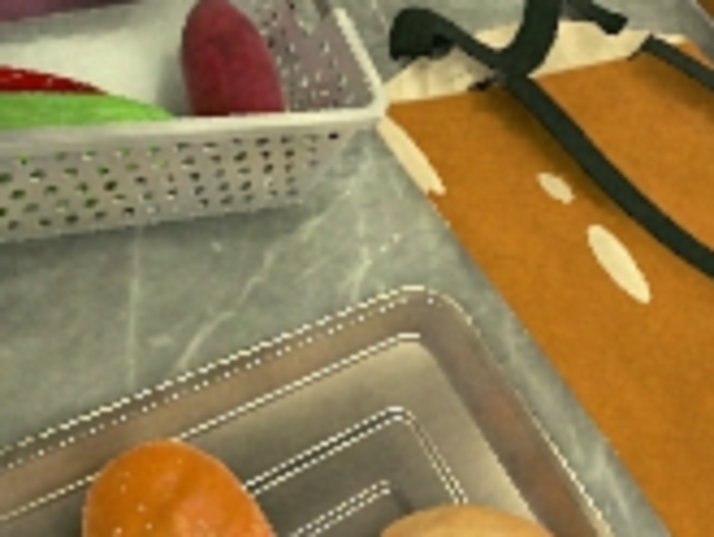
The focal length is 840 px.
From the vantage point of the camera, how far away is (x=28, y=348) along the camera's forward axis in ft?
1.149

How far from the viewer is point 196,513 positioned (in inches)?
11.66

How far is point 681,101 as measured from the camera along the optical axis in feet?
1.988

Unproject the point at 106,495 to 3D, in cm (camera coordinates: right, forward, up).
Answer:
(-7.8, 30.1, -7.2)

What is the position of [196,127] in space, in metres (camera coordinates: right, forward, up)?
(-0.058, 0.329, 0.056)

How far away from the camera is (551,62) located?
0.574 metres

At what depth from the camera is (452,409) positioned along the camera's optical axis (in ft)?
1.299

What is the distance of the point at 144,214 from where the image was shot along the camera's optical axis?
1.262 feet

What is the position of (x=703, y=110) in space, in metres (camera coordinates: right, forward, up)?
(0.274, 0.610, 0.124)

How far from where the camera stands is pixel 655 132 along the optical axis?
1.865 feet

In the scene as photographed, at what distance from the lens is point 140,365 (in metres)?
0.361

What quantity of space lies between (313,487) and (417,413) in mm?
61

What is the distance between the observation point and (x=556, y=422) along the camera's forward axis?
413mm
